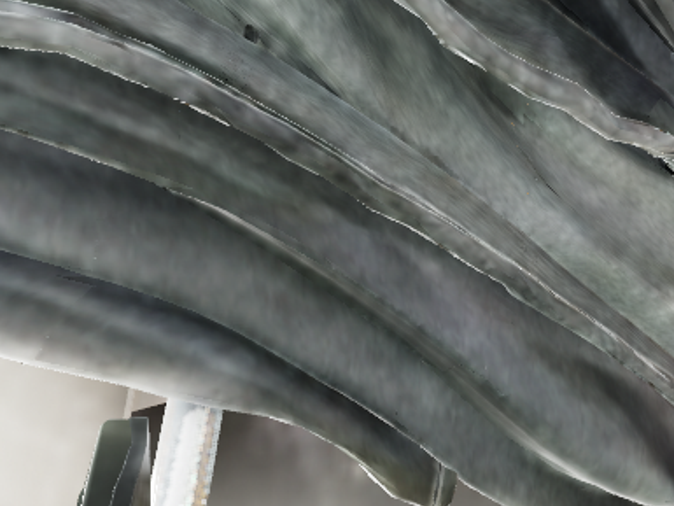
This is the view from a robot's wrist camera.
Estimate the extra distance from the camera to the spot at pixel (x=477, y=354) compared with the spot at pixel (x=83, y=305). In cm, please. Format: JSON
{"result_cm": 7.9}
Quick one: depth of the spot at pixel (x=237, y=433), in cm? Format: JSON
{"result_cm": 95.8}
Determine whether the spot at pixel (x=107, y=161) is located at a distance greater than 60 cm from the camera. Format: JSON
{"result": false}
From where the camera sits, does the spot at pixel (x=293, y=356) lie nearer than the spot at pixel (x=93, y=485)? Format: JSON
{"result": false}
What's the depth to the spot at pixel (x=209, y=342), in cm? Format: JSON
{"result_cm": 36.0}
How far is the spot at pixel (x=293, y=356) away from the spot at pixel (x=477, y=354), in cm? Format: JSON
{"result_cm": 7.9}
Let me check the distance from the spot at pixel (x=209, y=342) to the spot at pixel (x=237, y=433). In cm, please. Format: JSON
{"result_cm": 61.7}
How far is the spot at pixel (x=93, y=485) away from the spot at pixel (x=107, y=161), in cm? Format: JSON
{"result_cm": 20.9}
